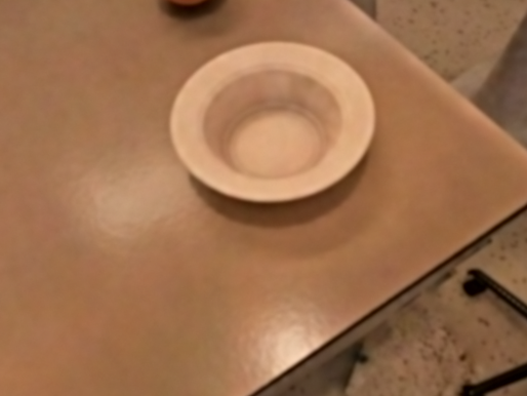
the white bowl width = 15.3 centimetres.
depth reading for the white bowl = 29.6 centimetres.
